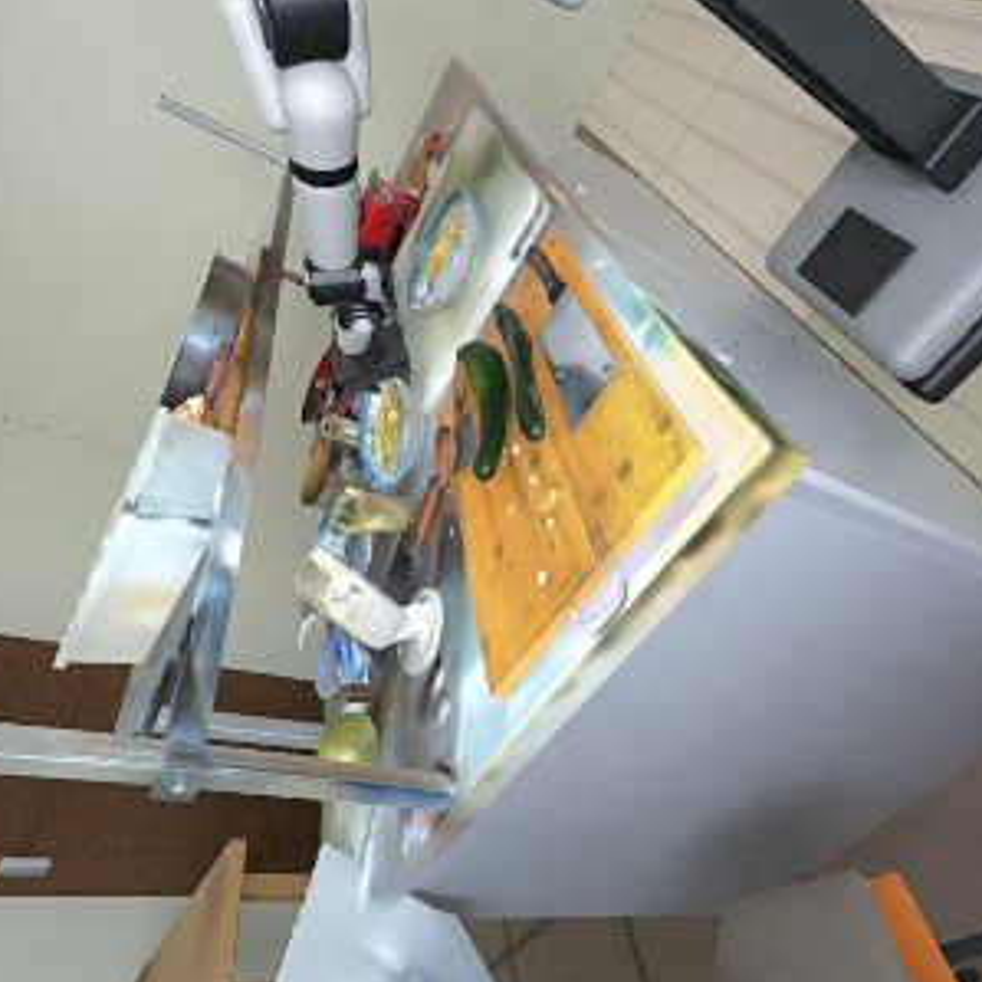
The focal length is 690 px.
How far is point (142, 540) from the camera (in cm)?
75.6
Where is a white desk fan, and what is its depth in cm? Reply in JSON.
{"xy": [356, 619], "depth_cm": 77.5}
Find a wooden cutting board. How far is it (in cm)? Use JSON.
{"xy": [576, 540], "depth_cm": 65.4}
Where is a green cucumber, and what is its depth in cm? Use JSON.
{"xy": [487, 389], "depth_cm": 85.3}
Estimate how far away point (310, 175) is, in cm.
63.0
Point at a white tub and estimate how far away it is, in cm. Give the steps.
Location: (139, 559)
Edges: (105, 663), (203, 426)
Apparent size = sqrt((203 - 105)^2 + (663 - 426)^2) = 256 px
Real size: about 31.4 cm
Depth = focal length * real size / apparent size = 690 * 31.4 / 256 = 84.6 cm
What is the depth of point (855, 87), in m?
1.03
